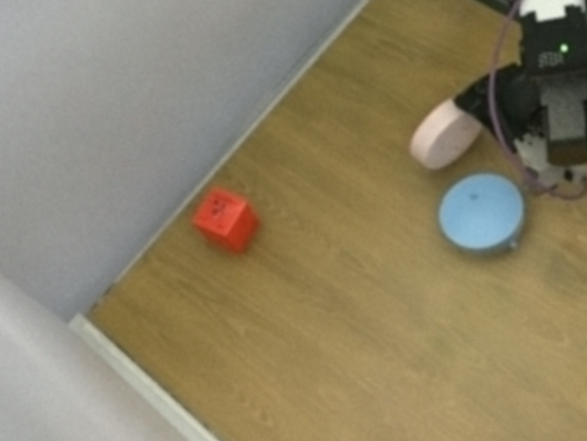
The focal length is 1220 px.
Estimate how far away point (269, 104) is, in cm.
182.5
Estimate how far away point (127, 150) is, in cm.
169.1
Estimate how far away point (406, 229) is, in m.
1.633
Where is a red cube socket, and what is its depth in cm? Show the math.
Location: (217, 220)
Edge pixels: (202, 205), (251, 236)
Size in pixels = √((251 − 202)² + (236 − 205)²) = 58 px
Physical size ≈ 8.2 cm
Depth = focal length × physical size ÷ size in pixels = 1220 × 8.2 ÷ 58 = 172.5 cm
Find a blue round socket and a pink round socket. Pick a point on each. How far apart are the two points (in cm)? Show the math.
Blue round socket: pixel (466, 213), depth ≈ 156.8 cm
Pink round socket: pixel (434, 136), depth ≈ 154.9 cm
Offset across the image ≈ 10.6 cm
Depth offset = 156.8 − 154.9 = 1.9 cm
Distance = √(offset across the image² + depth offset²) = √(10.6² + 1.9²) = 10.8 cm
